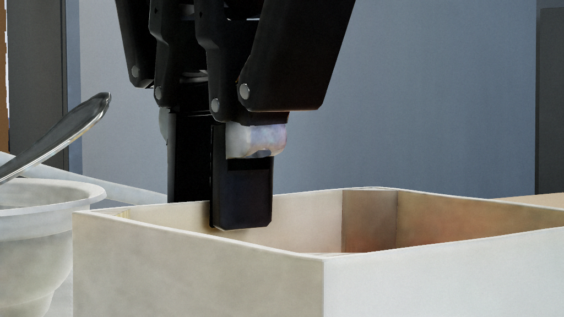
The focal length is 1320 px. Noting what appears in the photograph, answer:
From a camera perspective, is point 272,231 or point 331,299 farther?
point 272,231

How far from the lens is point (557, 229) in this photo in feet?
1.24

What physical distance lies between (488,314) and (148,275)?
10.2 centimetres

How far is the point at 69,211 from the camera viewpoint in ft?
1.71

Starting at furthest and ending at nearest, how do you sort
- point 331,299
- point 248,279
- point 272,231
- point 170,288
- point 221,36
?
point 272,231, point 221,36, point 170,288, point 248,279, point 331,299

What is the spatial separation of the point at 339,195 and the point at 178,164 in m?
0.06

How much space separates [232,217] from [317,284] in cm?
12.6

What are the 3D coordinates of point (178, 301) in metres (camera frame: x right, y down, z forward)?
(-0.030, 0.041, 0.379)

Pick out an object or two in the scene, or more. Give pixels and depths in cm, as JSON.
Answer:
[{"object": "metal spoon", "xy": [84, 123], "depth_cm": 43.6}]

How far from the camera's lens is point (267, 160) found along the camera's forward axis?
460mm

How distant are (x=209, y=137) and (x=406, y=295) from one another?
0.508ft

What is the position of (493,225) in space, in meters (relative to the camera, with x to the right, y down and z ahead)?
(0.073, 0.023, 0.453)

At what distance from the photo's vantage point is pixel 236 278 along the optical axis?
1.165 ft

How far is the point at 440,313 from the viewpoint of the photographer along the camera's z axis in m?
0.35

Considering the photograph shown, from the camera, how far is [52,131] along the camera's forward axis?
17.51 inches

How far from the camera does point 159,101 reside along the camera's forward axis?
474 millimetres

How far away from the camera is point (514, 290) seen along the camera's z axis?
1.205ft

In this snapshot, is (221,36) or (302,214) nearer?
(221,36)
